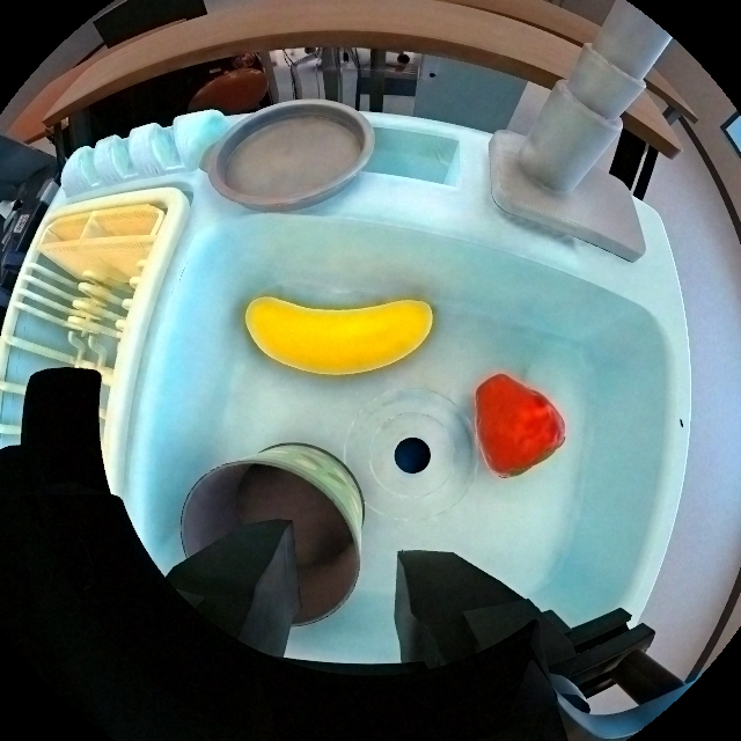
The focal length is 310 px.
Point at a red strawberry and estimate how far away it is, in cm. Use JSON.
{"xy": [516, 426], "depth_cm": 11.0}
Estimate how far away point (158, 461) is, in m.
0.095
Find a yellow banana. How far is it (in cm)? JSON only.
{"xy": [330, 338], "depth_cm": 12.2}
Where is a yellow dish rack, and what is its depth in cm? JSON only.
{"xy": [116, 230], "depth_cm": 10.6}
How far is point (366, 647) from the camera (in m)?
0.088
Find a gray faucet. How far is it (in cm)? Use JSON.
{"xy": [608, 221], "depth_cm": 9.5}
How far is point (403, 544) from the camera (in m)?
0.138
